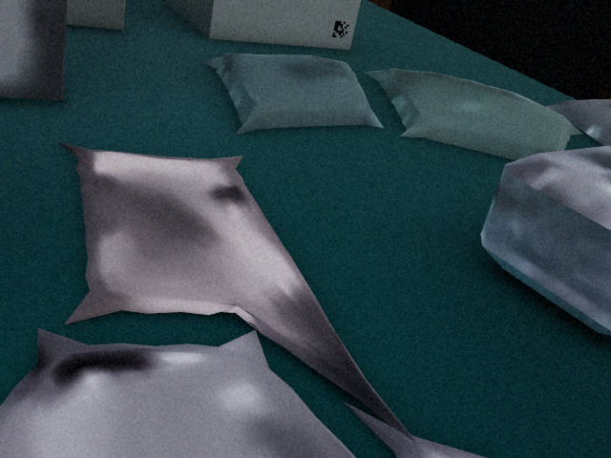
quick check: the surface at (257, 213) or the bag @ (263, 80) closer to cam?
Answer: The surface at (257, 213)
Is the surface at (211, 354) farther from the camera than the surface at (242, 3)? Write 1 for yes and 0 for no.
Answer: 0
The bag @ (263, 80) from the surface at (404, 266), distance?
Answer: Approximately 23.1 cm
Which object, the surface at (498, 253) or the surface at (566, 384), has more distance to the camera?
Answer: The surface at (498, 253)
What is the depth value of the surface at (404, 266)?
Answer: Approximately 35.6 cm
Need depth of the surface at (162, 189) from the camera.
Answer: Approximately 36.3 cm
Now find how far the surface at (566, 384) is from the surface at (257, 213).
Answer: Approximately 16.7 cm
